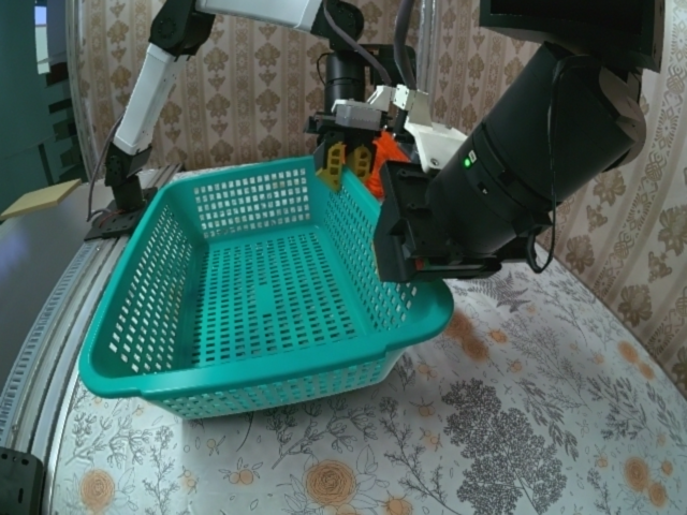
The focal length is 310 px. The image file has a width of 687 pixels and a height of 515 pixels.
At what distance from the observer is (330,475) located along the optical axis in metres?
0.200

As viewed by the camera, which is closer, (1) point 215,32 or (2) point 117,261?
(2) point 117,261

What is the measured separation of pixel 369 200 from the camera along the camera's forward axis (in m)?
0.316

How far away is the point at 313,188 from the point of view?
0.456 meters

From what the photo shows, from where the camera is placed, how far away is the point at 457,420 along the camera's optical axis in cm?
24.0

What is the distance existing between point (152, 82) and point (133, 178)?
0.683 ft

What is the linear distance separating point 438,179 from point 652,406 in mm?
386

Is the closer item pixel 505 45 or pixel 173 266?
pixel 173 266

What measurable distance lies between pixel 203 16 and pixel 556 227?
71.4cm

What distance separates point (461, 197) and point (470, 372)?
8.36 inches

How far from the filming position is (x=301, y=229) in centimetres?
47.2

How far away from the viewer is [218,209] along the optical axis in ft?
1.409

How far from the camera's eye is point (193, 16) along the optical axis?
0.331 metres

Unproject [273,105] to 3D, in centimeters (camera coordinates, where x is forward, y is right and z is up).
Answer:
(78.7, -19.6, 42.3)

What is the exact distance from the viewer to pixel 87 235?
45.7 centimetres

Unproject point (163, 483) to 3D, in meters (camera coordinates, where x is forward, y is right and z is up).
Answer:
(0.174, -0.143, -0.180)

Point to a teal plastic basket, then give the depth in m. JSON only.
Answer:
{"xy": [271, 368], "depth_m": 0.155}

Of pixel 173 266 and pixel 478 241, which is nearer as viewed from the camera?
pixel 478 241
